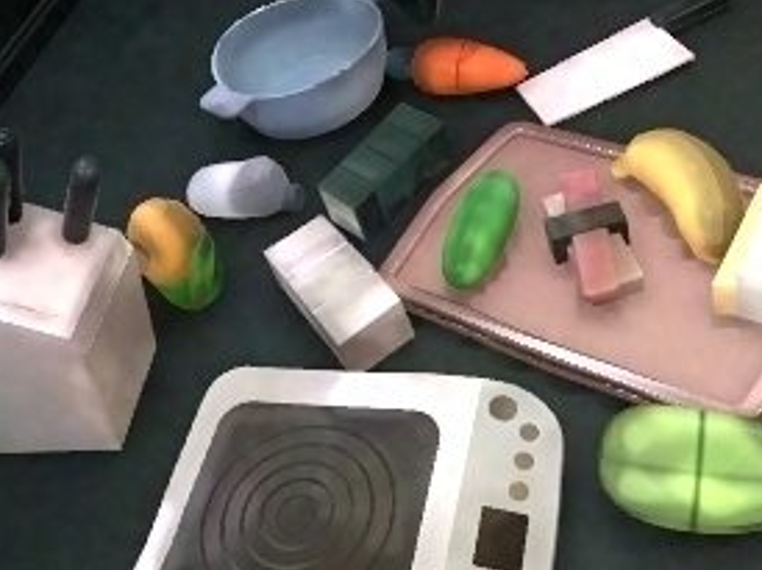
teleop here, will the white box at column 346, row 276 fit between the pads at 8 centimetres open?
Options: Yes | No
Yes
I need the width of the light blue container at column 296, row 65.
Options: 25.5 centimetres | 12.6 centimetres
12.6 centimetres
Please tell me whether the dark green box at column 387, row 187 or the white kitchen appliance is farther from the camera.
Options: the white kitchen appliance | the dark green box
the dark green box
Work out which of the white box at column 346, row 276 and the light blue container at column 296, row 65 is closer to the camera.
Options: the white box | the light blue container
the white box
